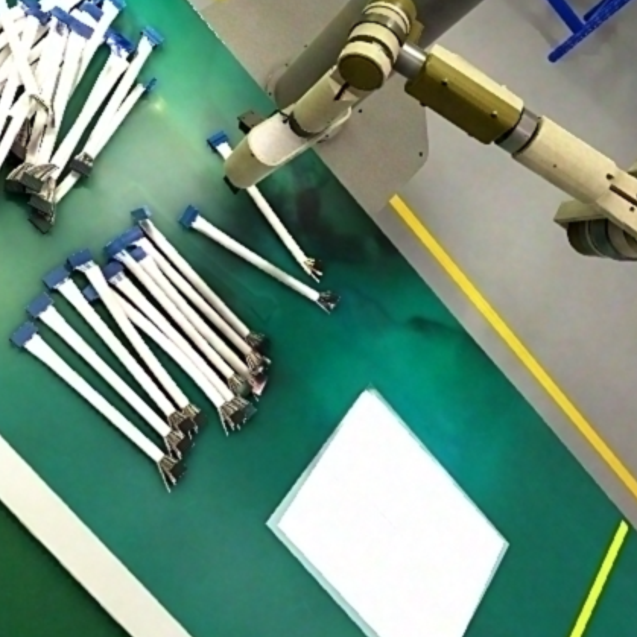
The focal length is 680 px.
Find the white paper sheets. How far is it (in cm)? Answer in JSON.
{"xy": [437, 567], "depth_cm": 89.0}
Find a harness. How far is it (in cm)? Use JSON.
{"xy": [99, 282], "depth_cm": 78.1}
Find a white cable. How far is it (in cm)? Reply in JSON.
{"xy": [285, 237], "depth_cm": 91.8}
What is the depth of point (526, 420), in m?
1.034
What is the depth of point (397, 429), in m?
0.922
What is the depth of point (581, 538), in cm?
101.8
